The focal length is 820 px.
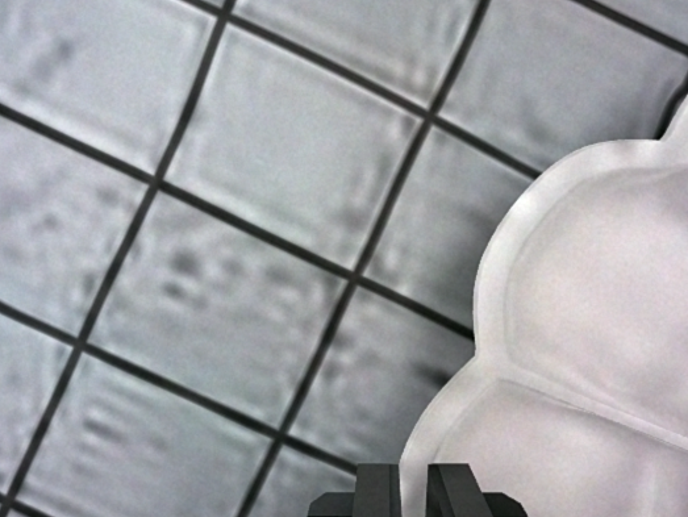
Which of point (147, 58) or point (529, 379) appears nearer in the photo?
point (529, 379)

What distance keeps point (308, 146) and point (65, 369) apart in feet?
0.24

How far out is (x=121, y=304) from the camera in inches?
7.09

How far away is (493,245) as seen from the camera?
0.13 meters

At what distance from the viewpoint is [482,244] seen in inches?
6.91

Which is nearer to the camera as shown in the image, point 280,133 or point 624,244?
point 624,244

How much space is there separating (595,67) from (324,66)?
5.9 centimetres

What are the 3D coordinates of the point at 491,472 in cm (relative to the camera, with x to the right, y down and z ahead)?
(2.6, 3.7, 14.1)

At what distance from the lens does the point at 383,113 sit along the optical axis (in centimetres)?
17.3

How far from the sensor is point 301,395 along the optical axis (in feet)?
0.59

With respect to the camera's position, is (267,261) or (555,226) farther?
(267,261)

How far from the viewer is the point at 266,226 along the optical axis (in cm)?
17.8

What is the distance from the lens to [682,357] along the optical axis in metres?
0.14

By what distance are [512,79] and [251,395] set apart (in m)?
0.09

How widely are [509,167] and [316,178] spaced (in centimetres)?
4.2

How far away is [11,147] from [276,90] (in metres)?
0.06

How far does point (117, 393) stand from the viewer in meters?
0.18

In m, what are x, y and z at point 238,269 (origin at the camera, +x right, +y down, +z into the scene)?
(-0.023, 0.002, 0.179)

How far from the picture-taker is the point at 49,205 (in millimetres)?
180

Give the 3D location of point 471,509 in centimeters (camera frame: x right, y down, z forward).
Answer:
(1.7, 3.4, 11.0)

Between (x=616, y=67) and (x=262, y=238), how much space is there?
3.37 inches
